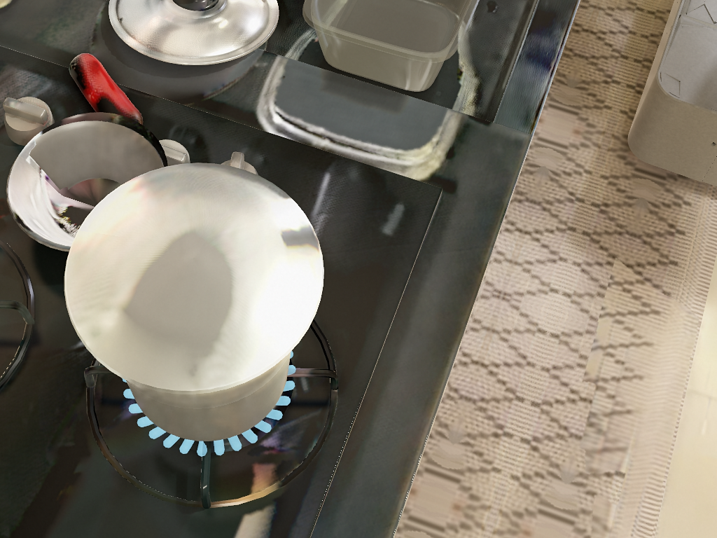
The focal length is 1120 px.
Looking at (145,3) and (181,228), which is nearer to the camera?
(181,228)

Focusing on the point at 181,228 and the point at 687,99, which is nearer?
the point at 181,228

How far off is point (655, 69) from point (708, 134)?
0.150m

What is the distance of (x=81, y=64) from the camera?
0.967m

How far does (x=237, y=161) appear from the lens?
0.915 metres

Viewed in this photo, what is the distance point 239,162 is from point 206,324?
11.30 inches

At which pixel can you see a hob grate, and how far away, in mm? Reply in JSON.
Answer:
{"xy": [91, 382], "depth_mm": 835}

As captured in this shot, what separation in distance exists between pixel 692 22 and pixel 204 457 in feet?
4.904

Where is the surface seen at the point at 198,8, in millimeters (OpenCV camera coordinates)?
(-143, -234, 1006)

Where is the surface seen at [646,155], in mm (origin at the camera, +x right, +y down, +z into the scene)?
(524, -207, 2040)

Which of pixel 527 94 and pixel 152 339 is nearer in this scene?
pixel 152 339

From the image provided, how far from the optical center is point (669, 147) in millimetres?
1998

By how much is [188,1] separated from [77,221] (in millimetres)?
235

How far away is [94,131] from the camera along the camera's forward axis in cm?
90.7

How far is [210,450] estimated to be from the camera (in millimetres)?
794

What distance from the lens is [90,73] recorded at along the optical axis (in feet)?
3.156

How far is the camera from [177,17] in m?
0.999

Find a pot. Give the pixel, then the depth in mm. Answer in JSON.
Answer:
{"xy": [244, 264], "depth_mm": 672}

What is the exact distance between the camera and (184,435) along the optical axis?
78.1cm
